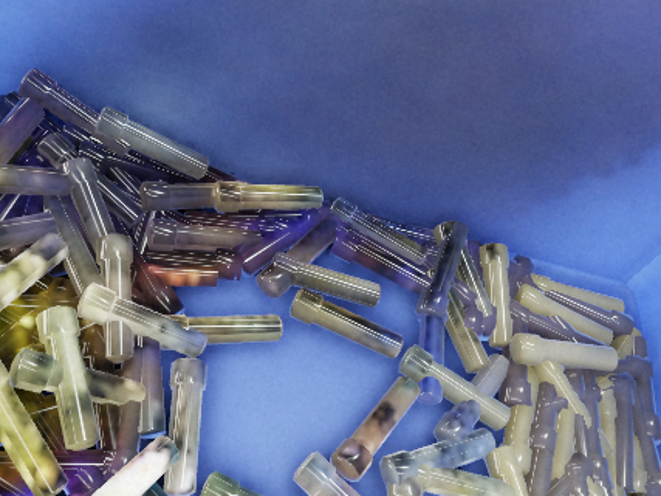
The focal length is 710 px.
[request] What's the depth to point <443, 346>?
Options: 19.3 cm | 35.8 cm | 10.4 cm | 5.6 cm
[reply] 35.8 cm
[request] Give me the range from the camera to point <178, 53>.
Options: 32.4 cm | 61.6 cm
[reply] 32.4 cm
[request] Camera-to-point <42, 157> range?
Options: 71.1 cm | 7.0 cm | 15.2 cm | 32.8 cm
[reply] 32.8 cm
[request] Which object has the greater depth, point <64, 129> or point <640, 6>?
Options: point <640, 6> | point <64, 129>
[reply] point <64, 129>
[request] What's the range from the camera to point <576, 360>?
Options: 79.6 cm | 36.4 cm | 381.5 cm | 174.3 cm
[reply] 36.4 cm
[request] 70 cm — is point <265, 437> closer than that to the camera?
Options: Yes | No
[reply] Yes
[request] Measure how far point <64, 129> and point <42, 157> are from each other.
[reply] 1.8 cm
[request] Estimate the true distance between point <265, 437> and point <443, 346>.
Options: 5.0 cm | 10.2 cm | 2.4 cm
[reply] 10.2 cm
